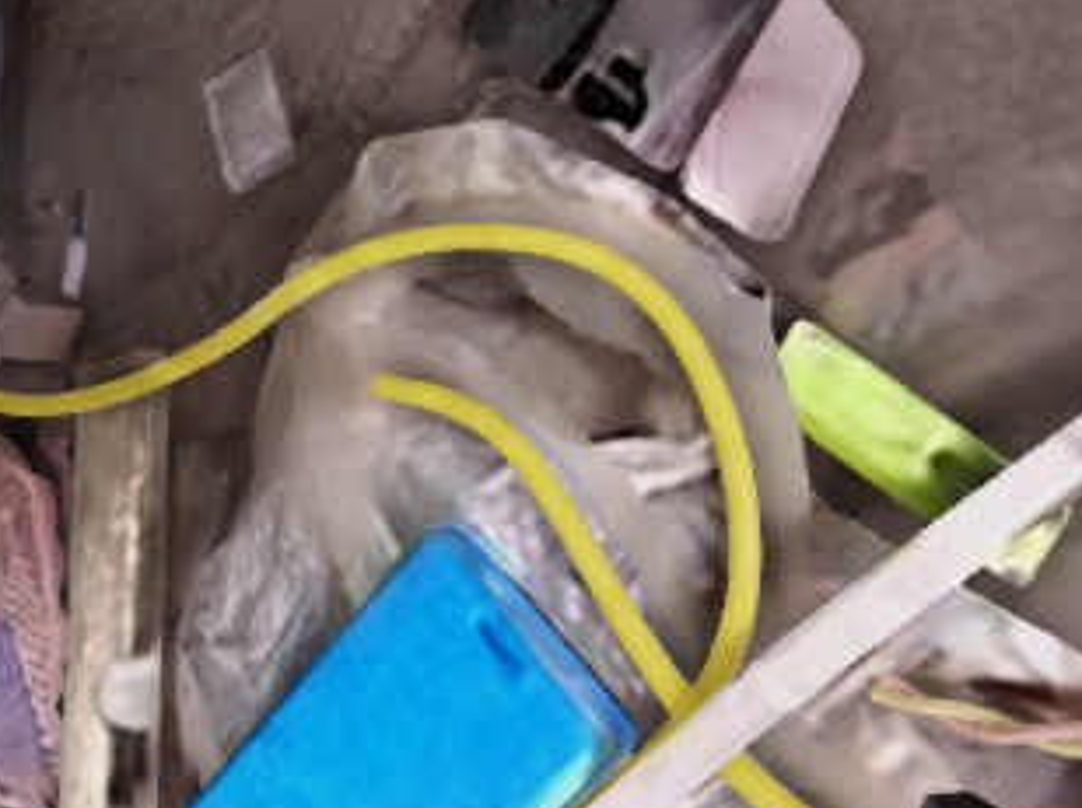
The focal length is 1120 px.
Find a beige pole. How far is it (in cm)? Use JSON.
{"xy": [106, 470], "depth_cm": 36.9}
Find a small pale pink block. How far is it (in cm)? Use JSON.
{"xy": [758, 166], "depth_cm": 27.3}
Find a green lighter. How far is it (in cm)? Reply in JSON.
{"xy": [838, 386], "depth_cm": 26.1}
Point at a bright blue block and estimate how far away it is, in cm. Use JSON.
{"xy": [435, 788], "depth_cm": 28.7}
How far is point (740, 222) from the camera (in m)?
0.274
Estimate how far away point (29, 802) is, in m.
0.401
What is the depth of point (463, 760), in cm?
28.5
